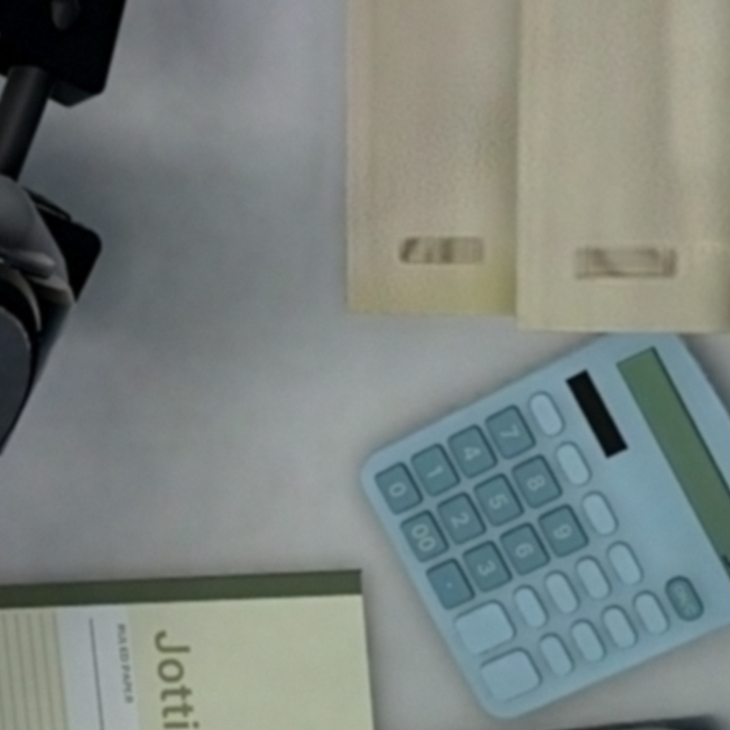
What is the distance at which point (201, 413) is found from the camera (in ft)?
2.35

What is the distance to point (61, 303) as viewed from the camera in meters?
0.44

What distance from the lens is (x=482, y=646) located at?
69.0 cm

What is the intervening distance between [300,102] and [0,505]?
0.697 feet

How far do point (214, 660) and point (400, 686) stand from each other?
7.8 cm

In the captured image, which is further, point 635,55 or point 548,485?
point 548,485

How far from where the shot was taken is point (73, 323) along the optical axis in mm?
723

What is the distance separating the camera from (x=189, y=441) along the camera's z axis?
0.72 meters

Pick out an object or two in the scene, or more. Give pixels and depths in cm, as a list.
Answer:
- light blue calculator (615, 446): 66.2 cm

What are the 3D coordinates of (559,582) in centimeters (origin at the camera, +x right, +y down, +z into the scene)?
(7.6, 8.5, 67.6)

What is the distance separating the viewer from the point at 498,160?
2.063 ft

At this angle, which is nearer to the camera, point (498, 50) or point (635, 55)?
point (635, 55)

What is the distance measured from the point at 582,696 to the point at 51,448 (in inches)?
9.57

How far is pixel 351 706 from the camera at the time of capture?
711 millimetres

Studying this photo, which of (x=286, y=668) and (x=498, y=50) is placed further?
(x=286, y=668)

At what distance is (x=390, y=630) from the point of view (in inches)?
28.02

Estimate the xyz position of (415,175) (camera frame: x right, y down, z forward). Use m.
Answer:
(0.018, -0.069, 0.635)

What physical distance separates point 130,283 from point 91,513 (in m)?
0.10
